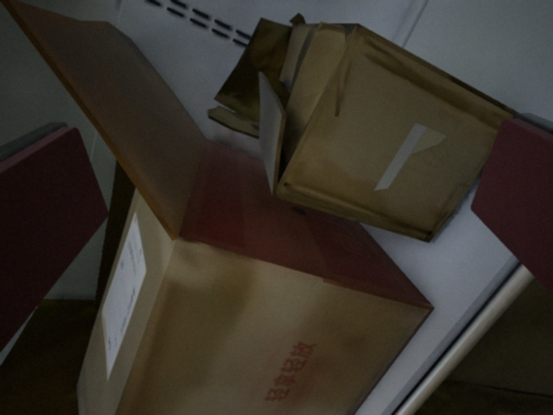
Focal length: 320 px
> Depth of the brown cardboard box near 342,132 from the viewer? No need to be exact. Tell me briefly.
About 8 inches from the camera.
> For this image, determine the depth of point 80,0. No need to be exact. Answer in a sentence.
The depth is 13 inches.
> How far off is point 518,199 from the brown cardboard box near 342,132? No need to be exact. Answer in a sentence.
It's about 6 inches.
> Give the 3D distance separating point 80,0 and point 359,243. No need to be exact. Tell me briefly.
15 inches
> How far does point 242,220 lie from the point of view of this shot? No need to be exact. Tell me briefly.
Roughly 9 inches from the viewpoint.
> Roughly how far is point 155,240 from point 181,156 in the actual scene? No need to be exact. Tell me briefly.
About 3 inches.
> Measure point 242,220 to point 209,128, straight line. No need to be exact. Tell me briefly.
8 inches or so.
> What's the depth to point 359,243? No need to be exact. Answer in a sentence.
I'd say 11 inches.
